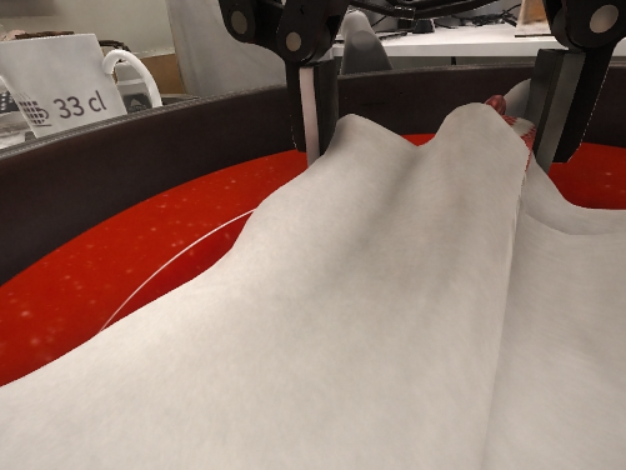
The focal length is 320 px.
What's the distance to the spot at (303, 89) from the camera position? Measure in cm. Just the number.
10.8
what is distance of the white mug @ (58, 103) to the camera
Measure in cm. Just the number.
28.3
If you measured straight from the white mug @ (58, 103) to the spot at (445, 126) with a ruler, what would you get? Measure in cm. Just the number.
33.0
